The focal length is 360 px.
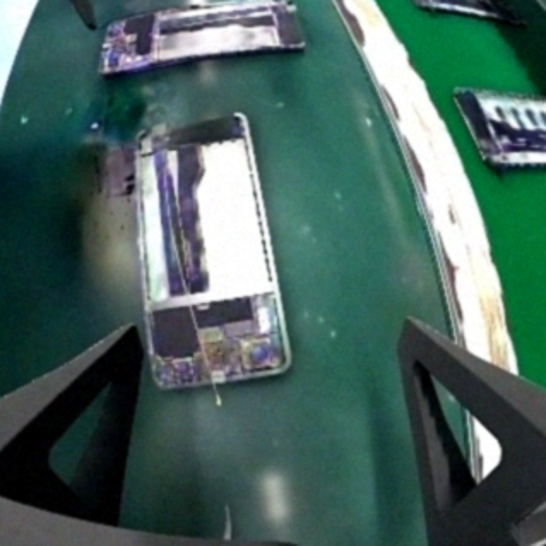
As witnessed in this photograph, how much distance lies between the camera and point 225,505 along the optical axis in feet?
0.552

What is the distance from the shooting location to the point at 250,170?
0.208 meters

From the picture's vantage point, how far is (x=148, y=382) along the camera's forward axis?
0.602ft

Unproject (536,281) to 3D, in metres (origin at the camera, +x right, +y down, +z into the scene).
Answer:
(0.188, 0.005, 0.207)

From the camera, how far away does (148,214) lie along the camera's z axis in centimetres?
20.2

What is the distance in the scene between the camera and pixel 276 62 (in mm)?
239

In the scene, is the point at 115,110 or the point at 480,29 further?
the point at 480,29

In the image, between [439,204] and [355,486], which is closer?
[355,486]

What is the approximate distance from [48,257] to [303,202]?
0.166m

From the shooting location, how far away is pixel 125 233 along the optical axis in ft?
0.667

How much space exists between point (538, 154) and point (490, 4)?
22.3cm

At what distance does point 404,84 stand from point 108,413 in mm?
279

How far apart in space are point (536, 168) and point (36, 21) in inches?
19.89

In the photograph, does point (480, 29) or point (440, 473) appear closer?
point (440, 473)

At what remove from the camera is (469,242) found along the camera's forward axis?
0.678 ft

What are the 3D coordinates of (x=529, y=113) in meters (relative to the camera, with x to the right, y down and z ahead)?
(0.229, -0.143, 0.239)

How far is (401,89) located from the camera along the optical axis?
0.768ft
